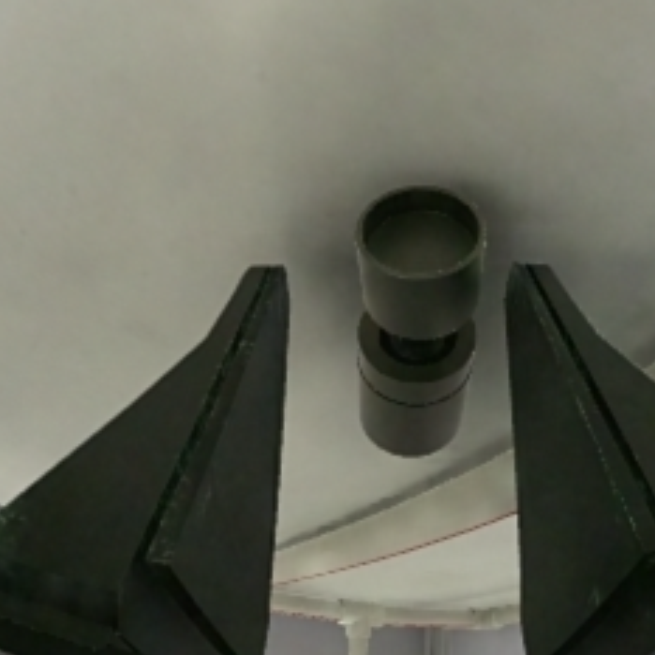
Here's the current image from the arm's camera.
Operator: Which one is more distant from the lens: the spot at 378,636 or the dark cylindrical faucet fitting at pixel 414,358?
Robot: the spot at 378,636
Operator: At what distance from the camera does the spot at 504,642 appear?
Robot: 67.7 cm
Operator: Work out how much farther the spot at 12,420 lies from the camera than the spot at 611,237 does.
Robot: 14.7 cm
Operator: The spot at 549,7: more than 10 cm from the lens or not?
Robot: nope
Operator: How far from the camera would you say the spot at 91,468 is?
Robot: 6.6 cm
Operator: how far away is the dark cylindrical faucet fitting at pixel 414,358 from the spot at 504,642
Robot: 75.0 cm
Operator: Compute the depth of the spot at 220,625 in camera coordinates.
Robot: 7.4 cm
